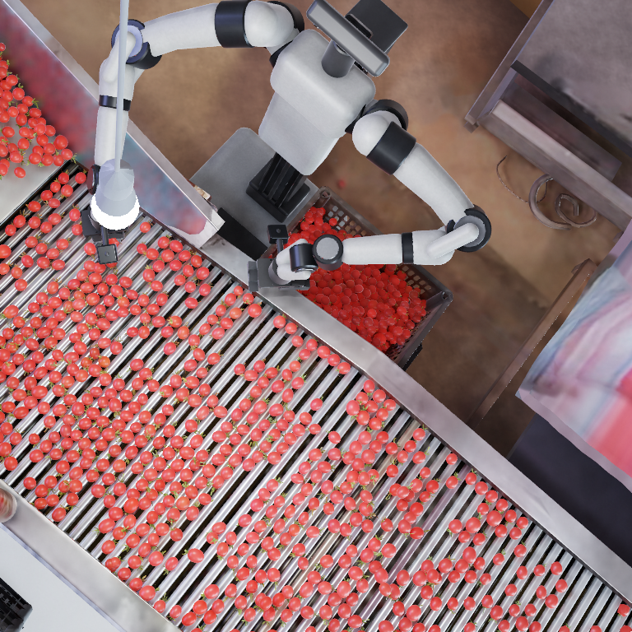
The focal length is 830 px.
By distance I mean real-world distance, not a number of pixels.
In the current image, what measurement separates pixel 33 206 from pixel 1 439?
58.1 cm

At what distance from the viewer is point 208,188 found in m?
2.63

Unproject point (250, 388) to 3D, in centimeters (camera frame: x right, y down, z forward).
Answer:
(-14.8, 16.3, 188.1)

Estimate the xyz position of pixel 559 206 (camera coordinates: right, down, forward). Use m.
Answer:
(0.929, -0.415, 3.160)

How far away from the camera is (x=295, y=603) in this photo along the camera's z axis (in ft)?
5.71

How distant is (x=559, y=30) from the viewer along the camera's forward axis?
9.669ft

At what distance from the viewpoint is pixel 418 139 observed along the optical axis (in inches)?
120.83

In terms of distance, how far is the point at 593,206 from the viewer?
3051 millimetres

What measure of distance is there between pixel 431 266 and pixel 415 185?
1.38 meters

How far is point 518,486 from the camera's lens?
190.5cm

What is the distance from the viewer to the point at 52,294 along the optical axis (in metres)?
2.03

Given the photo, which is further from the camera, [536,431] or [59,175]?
[536,431]

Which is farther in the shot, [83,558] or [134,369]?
[134,369]

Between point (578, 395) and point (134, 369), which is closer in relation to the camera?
point (134, 369)

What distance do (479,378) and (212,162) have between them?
1.19 m

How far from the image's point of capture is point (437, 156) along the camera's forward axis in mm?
3074

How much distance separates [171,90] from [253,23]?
4.552ft
